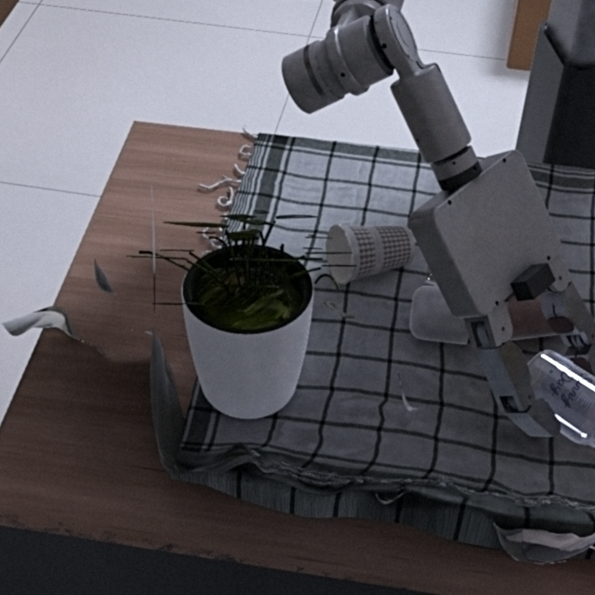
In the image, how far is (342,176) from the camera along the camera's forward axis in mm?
1616

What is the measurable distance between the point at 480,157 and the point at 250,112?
1.431 metres

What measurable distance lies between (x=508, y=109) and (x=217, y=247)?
67.44 inches

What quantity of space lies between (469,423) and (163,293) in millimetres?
419

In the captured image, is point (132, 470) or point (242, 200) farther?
point (242, 200)

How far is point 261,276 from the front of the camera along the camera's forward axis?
122.5 cm

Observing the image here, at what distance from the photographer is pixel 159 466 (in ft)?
4.106

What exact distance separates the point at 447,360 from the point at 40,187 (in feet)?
5.392

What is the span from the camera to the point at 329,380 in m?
1.342

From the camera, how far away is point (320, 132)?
294.2cm

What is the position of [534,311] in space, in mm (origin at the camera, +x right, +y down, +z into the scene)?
(277, 16, 1351)

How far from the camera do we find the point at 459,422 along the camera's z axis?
4.266ft

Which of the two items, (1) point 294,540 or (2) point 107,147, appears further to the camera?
(2) point 107,147

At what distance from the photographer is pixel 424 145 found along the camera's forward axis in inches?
46.87

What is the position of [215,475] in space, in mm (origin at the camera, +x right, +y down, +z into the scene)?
(-88, 190, 1216)

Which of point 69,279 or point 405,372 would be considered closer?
point 405,372

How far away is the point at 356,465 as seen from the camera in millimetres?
1249
